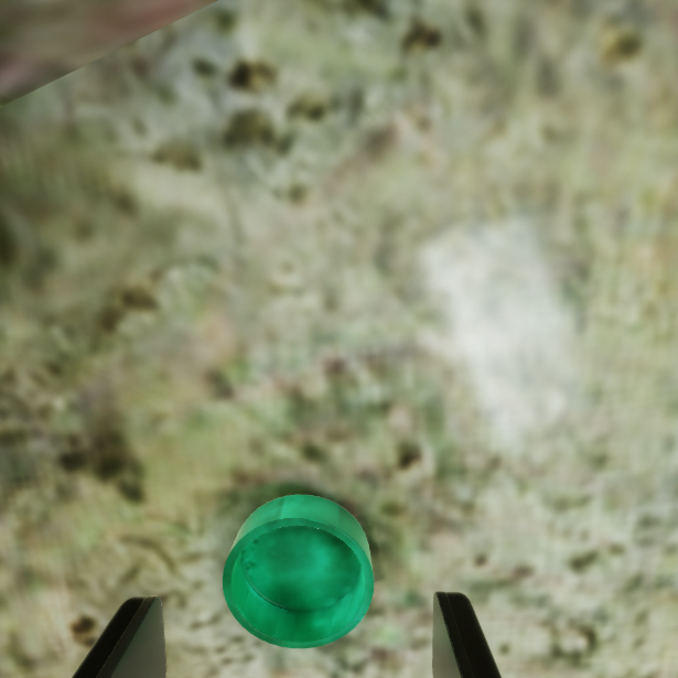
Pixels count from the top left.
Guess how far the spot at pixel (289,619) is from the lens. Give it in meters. 0.088 m
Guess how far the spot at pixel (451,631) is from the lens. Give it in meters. 0.062 m
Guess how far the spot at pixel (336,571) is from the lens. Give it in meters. 0.089 m
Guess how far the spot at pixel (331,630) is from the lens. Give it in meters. 0.084 m
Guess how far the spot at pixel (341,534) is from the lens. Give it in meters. 0.079 m
